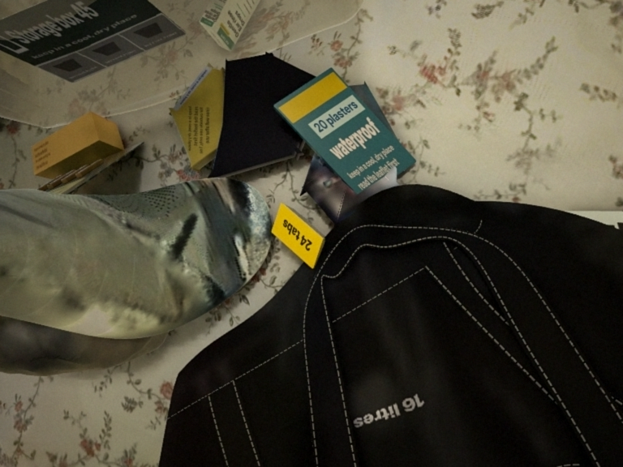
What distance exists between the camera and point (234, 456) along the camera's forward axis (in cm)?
30.4

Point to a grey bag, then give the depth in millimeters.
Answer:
(111, 302), 308 millimeters

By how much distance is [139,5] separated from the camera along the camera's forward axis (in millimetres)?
301

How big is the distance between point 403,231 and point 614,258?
0.158m

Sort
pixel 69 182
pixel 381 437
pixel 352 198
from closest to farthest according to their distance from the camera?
pixel 381 437 < pixel 352 198 < pixel 69 182

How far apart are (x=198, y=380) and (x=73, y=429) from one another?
9.98 inches

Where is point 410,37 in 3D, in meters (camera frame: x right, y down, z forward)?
(0.117, -0.230, 0.413)

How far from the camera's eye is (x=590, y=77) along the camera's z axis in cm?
35.3

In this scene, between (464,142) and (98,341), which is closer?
(98,341)

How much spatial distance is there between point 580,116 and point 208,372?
0.458 meters

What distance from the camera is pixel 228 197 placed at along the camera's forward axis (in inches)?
15.14

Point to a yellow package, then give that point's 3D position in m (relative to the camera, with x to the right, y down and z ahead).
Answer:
[286,230], at (-0.026, -0.003, 0.375)

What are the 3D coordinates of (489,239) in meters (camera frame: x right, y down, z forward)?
(0.156, 0.005, 0.309)

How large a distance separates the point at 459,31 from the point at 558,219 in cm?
24.2

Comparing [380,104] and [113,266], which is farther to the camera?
[380,104]

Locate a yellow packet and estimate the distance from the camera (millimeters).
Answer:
(202,100), 442 millimeters

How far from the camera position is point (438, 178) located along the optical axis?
1.274ft

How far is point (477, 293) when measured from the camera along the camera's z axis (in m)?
0.278

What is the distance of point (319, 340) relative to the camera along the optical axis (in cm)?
31.8

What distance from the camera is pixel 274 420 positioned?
0.310 metres
